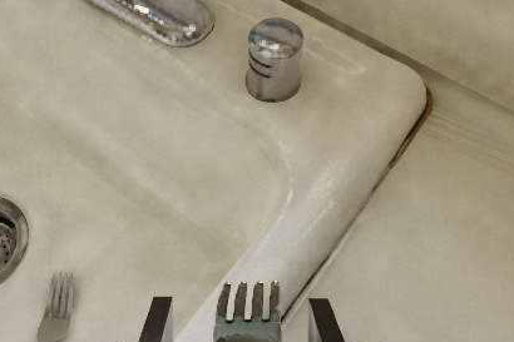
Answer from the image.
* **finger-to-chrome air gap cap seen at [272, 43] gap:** 9.5 inches.
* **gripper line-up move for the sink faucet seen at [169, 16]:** Left by 2.3 inches and up by 5.3 inches.
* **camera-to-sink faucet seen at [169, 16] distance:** 18.6 inches.
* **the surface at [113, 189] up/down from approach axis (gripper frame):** Down by 1.7 inches.
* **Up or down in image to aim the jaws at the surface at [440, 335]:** Down.
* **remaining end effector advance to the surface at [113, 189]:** 16.0 inches.
